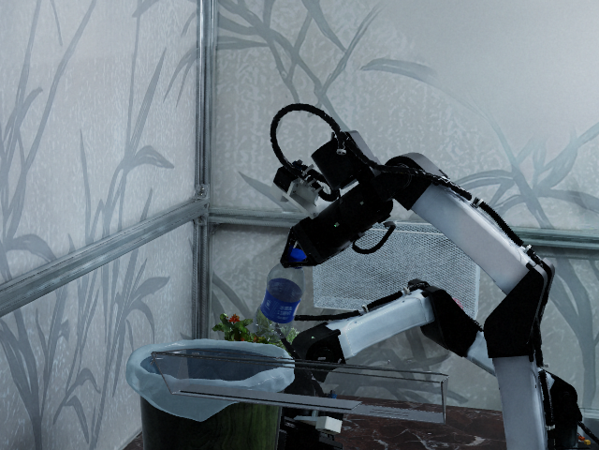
Input: Depth to the clear plastic bottle located at (268, 324), please. No need to be exact.
Output: about 2.0 meters
Input: Depth reading at pixel (462, 314)? No need to be exact.
Output: about 2.3 meters
Input: What's the depth to the clear container located at (246, 375)? No need to be exact.
Output: about 1.6 meters
Input: what is distance of pixel (524, 445) to the camera
No need to be exact.
Output: about 1.8 meters
Input: Range to the white wire mesh basket located at (338, 300)? No need to be exact.
Output: about 2.8 meters
Input: Less than 3.7 meters between the lens and pixel (338, 223)?
Output: yes
Input: Say the depth of pixel (438, 281). No need to be exact.
Output: about 2.8 meters
